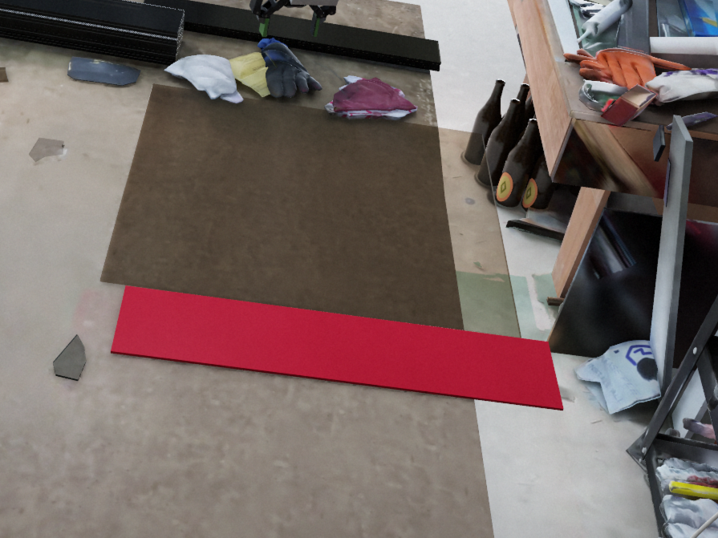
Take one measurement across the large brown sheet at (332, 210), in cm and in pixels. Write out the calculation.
True size ≈ 59.0 cm
Endpoints: (126, 182), (502, 234)
Size in the image = √((502 - 126)² + (234 - 182)²) = 380 px
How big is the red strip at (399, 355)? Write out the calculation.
True size ≈ 59.3 cm
Endpoints: (117, 319), (555, 376)
Size in the image = √((555 - 117)² + (376 - 319)²) = 442 px
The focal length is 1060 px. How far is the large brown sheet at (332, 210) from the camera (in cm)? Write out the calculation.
Distance = focal length · true size / size in the image = 1060 · 59.0 / 380 = 164.6 cm
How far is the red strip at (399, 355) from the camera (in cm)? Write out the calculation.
Distance = focal length · true size / size in the image = 1060 · 59.3 / 442 = 142.2 cm
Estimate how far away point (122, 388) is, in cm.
130.7
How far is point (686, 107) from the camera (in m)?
2.330
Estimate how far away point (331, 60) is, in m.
2.026
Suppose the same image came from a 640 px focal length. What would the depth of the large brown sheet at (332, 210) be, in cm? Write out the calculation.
Distance = focal length · true size / size in the image = 640 · 59.0 / 380 = 99.4 cm
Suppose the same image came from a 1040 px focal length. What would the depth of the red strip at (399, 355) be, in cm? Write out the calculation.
Distance = focal length · true size / size in the image = 1040 · 59.3 / 442 = 139.5 cm
